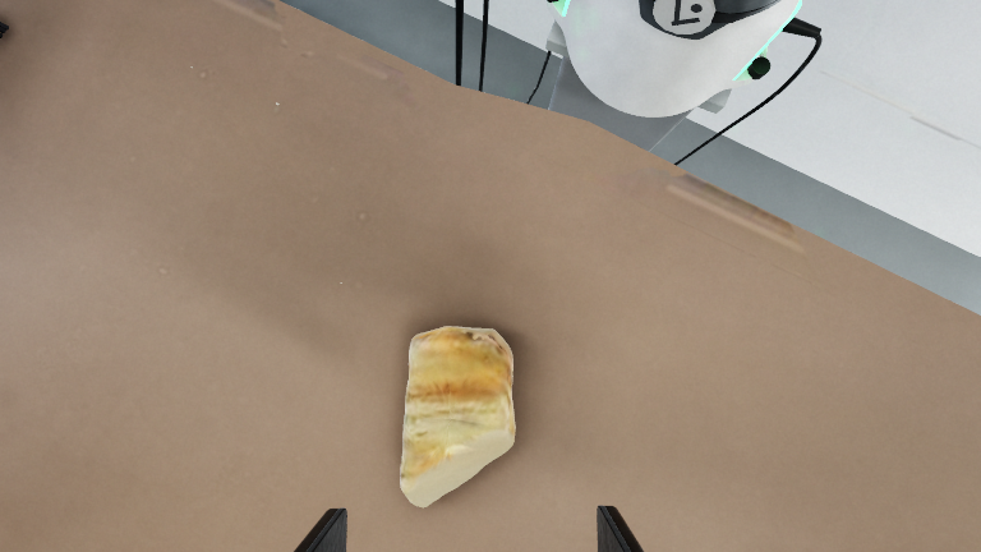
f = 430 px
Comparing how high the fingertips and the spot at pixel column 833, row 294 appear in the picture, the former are lower.
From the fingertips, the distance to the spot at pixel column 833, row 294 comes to 9.1 inches.
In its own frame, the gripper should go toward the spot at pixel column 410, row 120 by 1.6 inches to the left and 7.3 inches up.
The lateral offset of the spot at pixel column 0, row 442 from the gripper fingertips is 10.3 inches to the left.
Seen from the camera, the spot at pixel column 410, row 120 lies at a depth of 9.8 inches.
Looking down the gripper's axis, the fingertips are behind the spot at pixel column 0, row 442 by 3.0 inches.
